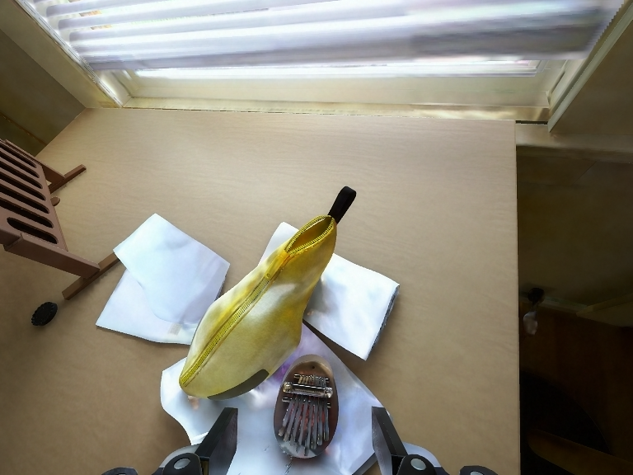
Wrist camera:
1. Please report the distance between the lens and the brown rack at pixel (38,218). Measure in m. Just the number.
0.33
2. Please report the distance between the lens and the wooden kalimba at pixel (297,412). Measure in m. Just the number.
0.19
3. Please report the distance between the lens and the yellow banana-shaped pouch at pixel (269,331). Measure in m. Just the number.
0.21
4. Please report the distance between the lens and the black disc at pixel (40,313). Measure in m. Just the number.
0.33
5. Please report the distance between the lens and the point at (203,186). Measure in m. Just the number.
0.39
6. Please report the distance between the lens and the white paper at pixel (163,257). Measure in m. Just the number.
0.32
